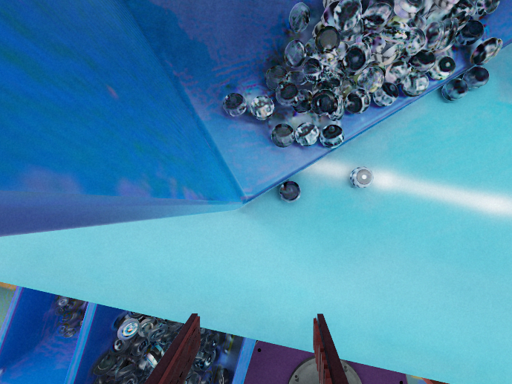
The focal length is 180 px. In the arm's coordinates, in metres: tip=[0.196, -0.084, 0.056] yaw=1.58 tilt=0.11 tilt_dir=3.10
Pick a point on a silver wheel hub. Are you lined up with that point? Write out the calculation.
Silver wheel hub: pixel (366, 178)
Where the gripper would land: (265, 277)
Offset right in the image ≈ 0.104 m
Offset up in the image ≈ 0.104 m
Image right, in the arm's axes = (cos(yaw), sin(yaw)) = (cos(1.58), sin(1.58)) = (-0.009, 1.000)
Image up, in the arm's axes = (-sin(yaw), cos(yaw)) = (-1.000, -0.009)
Move = offset right × image right + offset up × image up = 0.104 × (-0.009, 1.000) + 0.104 × (-1.000, -0.009) = (-0.105, 0.103) m
Target = tip + move = (0.196, -0.084) + (-0.105, 0.103) = (0.091, 0.019) m
Distance to move = √((-0.105)² + 0.103²) = 0.147 m
Lined up (within 0.02 m)? 0.147 ≥ 0.02, so no
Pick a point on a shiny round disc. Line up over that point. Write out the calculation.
Shiny round disc: pixel (472, 81)
Where the gripper would land: (265, 277)
Offset right in the image ≈ 0.221 m
Offset up in the image ≈ 0.208 m
Image right, in the arm's axes = (cos(yaw), sin(yaw)) = (cos(1.58), sin(1.58)) = (-0.009, 1.000)
Image up, in the arm's axes = (-sin(yaw), cos(yaw)) = (-1.000, -0.009)
Move = offset right × image right + offset up × image up = 0.221 × (-0.009, 1.000) + 0.208 × (-1.000, -0.009) = (-0.210, 0.219) m
Target = tip + move = (0.196, -0.084) + (-0.210, 0.219) = (-0.014, 0.135) m
Distance to move = √((-0.210)² + 0.219²) = 0.303 m
Lined up already (within 0.02 m)? 0.303 ≥ 0.02, so no
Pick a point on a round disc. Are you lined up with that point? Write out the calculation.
Round disc: pixel (389, 94)
Where the gripper would land: (265, 277)
Offset right in the image ≈ 0.120 m
Offset up in the image ≈ 0.184 m
Image right, in the arm's axes = (cos(yaw), sin(yaw)) = (cos(1.58), sin(1.58)) = (-0.009, 1.000)
Image up, in the arm's axes = (-sin(yaw), cos(yaw)) = (-1.000, -0.009)
Move = offset right × image right + offset up × image up = 0.120 × (-0.009, 1.000) + 0.184 × (-1.000, -0.009) = (-0.185, 0.118) m
Target = tip + move = (0.196, -0.084) + (-0.185, 0.118) = (0.011, 0.034) m
Distance to move = √((-0.185)² + 0.118²) = 0.219 m
Lined up (within 0.02 m)? 0.219 ≥ 0.02, so no
